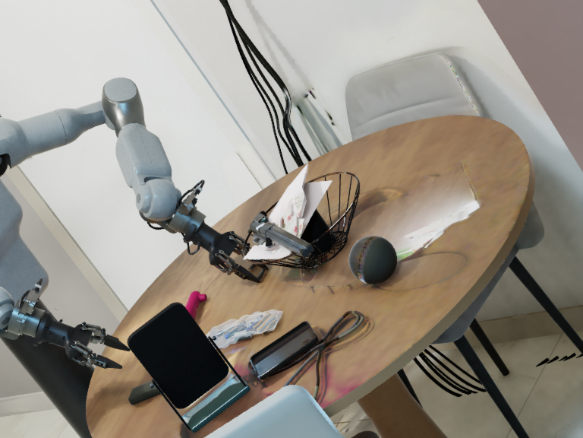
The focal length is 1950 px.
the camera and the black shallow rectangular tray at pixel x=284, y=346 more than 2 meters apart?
Yep
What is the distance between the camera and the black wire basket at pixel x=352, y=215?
Estimated at 4.26 meters.
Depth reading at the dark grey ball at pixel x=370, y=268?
The camera is 4.03 meters from the dark grey ball at pixel x=370, y=268.
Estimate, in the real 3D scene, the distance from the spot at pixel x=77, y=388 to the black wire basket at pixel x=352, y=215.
Looks like 0.82 meters.
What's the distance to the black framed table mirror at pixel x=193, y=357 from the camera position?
The depth is 4.01 meters.
